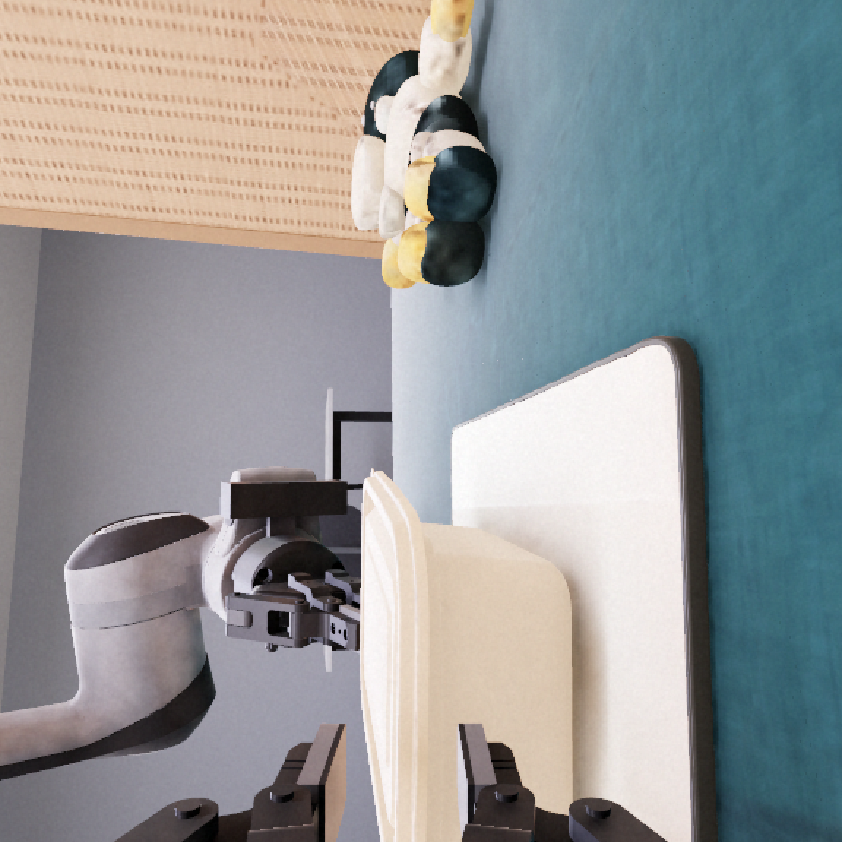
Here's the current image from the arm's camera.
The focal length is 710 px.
Tell me whether the surface at (455,142) is left or right of the end effector.

Right

How far do I need to slide sideways to line up with the surface at (459,31) in inches?

1.0 inches to the right

Along the direction of approach, how far does the surface at (455,142) lie ahead of the tips in inches?

7.6 inches

wrist cam says up or down from the gripper's centerline for the surface at (455,142)?

Up

Before grasping, in my camera's picture, do I need to go up or down to point straight at the surface at (459,31)?

Up

